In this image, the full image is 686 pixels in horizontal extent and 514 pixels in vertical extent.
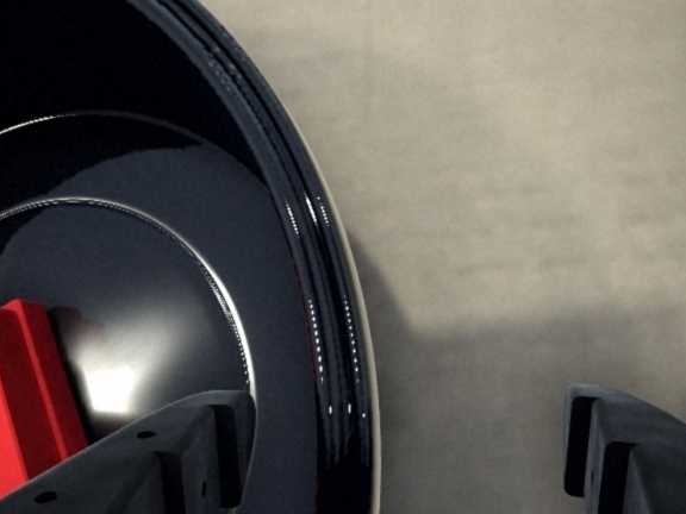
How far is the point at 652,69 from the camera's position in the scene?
0.096 meters

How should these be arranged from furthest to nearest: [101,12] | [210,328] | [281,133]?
[210,328] > [101,12] > [281,133]

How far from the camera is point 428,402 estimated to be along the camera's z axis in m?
0.097

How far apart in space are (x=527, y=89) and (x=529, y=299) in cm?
3.6

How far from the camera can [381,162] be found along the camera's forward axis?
0.348 feet

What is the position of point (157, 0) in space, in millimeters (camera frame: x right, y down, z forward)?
(-21, -30, 72)

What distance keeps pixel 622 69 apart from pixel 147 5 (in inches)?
2.88

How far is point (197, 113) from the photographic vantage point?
101 mm

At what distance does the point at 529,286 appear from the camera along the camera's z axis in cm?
9.5

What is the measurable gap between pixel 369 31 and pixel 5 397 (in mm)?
87

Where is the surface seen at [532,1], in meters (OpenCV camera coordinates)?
(0.033, -0.044, 0.103)

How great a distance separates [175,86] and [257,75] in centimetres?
3.4

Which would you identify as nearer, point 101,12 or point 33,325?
point 101,12

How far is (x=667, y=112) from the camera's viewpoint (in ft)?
0.308

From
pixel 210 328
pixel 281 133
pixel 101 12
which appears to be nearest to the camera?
pixel 281 133

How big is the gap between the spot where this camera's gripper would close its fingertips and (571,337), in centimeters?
3.7

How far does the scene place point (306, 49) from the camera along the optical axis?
4.49 inches

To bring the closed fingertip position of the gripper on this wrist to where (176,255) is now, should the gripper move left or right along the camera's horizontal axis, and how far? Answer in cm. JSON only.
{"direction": "left", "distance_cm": 3.6}

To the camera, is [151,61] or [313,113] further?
[313,113]

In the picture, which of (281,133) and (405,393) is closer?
(281,133)

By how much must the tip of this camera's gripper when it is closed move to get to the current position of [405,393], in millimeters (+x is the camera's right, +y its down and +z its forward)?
(4, 5, 28)

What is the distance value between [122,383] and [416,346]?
2.09 inches

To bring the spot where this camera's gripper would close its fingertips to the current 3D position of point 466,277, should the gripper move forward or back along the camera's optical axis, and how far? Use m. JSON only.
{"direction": "forward", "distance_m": 0.028}

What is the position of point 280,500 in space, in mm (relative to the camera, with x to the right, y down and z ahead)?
(-10, 39, 98)

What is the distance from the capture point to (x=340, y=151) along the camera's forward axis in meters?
0.109

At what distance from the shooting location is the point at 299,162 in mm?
62

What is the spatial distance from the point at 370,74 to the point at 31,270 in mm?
75
